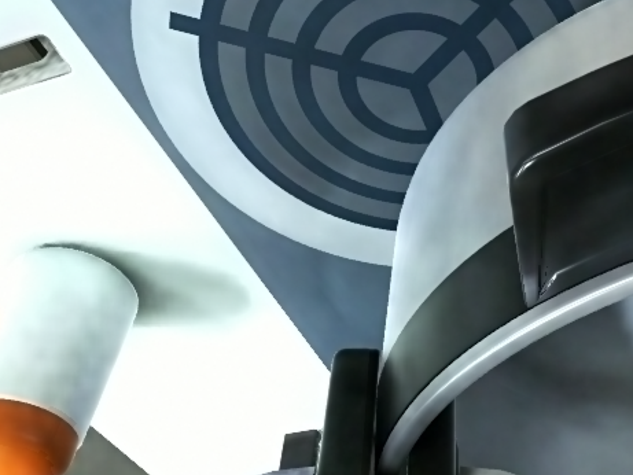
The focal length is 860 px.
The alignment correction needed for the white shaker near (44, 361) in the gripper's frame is 8.6 centimetres to the left and 3.0 centimetres down.
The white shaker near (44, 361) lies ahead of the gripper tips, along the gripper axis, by 5.0 centimetres.
